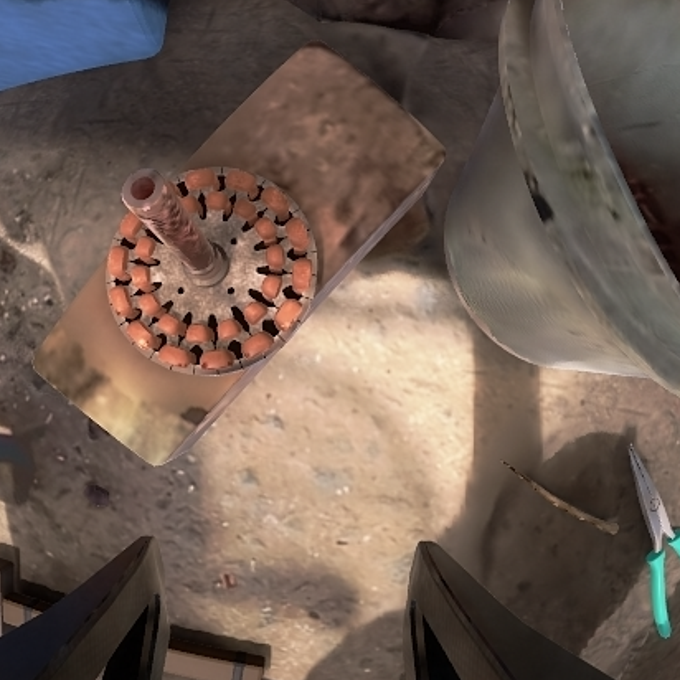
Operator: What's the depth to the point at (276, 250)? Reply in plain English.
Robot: The camera's distance to the point at (276, 250) comes out to 265 millimeters.
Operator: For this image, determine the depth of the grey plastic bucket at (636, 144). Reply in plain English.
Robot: Measured from the camera, the grey plastic bucket at (636, 144) is 324 millimeters away.
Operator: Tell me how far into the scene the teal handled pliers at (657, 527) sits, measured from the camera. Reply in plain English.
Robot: The image puts the teal handled pliers at (657, 527) at a depth of 350 millimeters.
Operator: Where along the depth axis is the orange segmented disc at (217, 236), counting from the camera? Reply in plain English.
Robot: The estimated depth of the orange segmented disc at (217, 236) from the camera is 271 millimeters.
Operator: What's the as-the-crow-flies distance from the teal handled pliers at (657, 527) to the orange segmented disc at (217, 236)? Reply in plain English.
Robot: A straight line from the teal handled pliers at (657, 527) to the orange segmented disc at (217, 236) would be 422 millimeters long.
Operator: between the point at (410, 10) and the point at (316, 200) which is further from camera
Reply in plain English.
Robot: Of the point at (410, 10) and the point at (316, 200), the more remote from the camera is the point at (410, 10).
